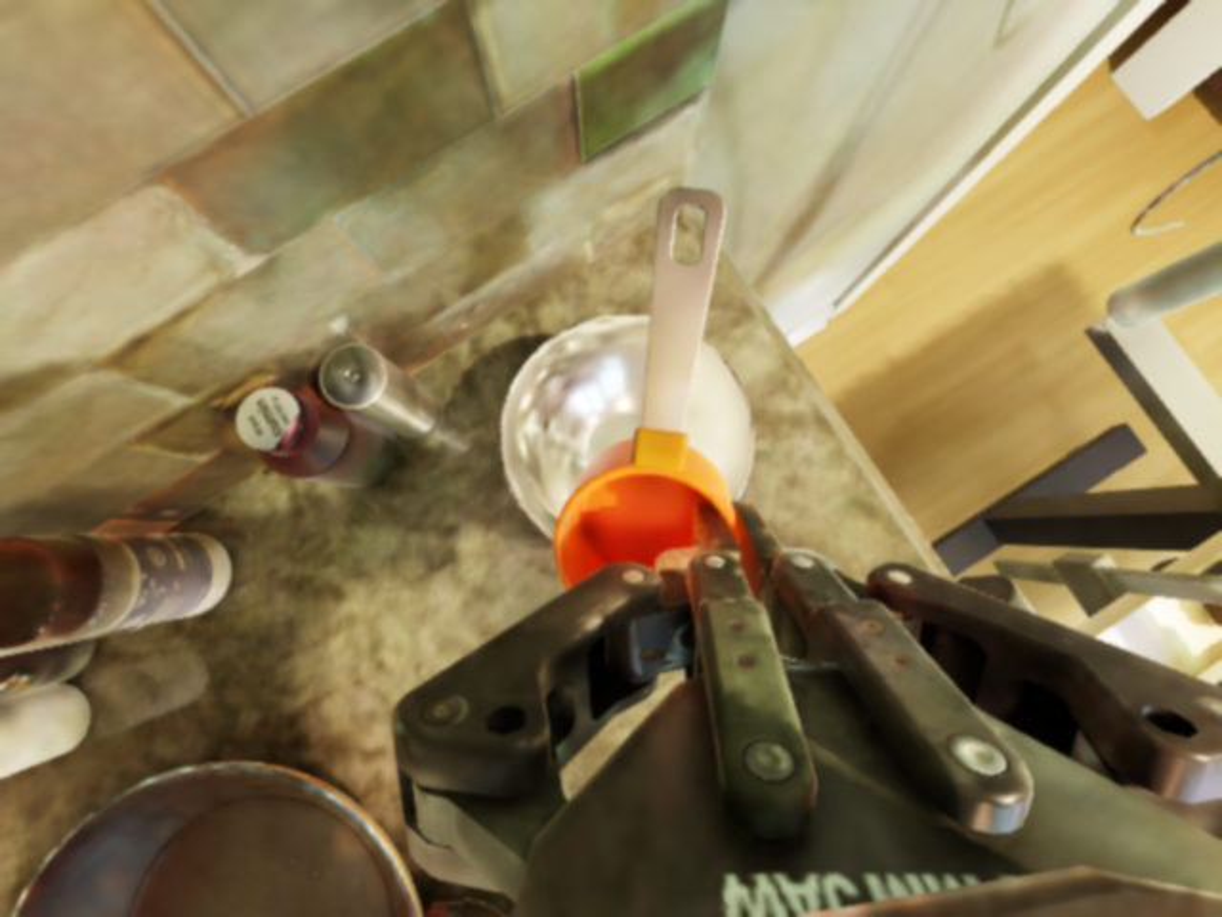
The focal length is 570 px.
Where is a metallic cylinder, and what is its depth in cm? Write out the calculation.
Position in the image: (369, 379)
Endpoints: (367, 419), (393, 364)
Span in the image = √((393 − 367)² + (419 − 364)²) = 61 px
Physical span ≈ 3.0 cm
Depth = focal length × physical span ÷ span in the image = 570 × 3.0 ÷ 61 = 28.0 cm
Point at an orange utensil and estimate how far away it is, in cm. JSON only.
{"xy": [644, 509], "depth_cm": 18.4}
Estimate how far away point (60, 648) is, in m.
0.298
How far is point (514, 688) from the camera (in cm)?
8.7
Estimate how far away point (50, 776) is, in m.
0.312
